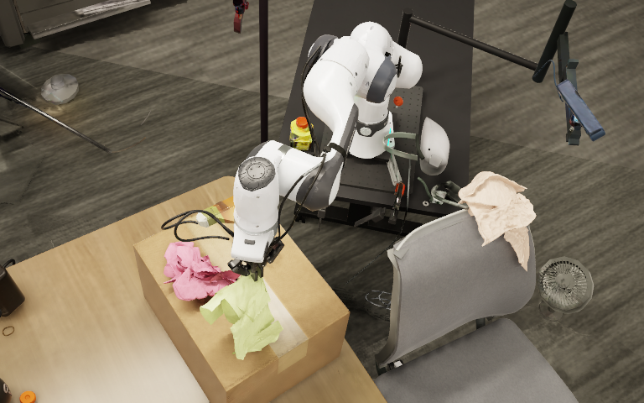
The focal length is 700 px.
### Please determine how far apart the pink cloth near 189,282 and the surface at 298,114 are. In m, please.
0.86 meters

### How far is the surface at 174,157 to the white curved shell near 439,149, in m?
1.54 meters

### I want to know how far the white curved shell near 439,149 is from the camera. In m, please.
2.05 meters

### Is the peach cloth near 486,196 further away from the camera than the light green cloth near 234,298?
Yes

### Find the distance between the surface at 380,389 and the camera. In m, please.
2.06 meters

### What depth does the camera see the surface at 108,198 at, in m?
3.05 meters

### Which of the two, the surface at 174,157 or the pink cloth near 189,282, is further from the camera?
The surface at 174,157

